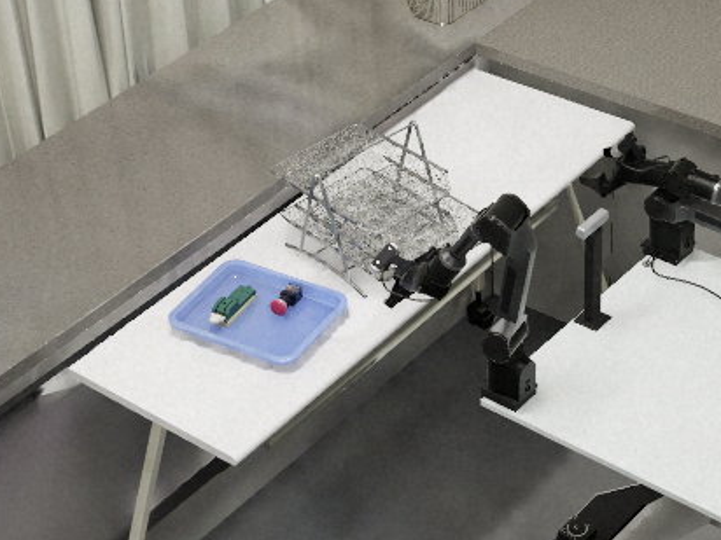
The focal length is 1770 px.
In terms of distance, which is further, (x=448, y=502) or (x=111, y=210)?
(x=448, y=502)

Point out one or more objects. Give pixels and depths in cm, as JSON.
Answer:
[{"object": "silver mesh rack", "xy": [410, 205], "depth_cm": 387.2}, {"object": "blue tray", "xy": [296, 325], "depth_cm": 381.0}]

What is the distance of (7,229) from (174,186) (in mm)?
397

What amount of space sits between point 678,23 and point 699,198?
912 mm

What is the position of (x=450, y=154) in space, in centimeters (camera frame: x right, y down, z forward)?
(21.9, -28.1, 431.0)

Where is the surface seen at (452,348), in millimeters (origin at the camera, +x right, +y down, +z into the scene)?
(256, 219, 4940)

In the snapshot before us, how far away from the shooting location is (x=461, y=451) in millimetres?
4605

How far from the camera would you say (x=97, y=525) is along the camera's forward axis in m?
4.05

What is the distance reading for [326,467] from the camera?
4.59 meters

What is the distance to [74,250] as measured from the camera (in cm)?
392.2

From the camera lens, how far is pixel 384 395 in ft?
15.74

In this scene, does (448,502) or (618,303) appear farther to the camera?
(448,502)

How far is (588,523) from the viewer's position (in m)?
4.21

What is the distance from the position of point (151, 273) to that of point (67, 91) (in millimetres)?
704

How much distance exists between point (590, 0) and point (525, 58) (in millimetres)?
336

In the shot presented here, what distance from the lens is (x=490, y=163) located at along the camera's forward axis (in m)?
4.27

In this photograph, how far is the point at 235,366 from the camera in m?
3.72
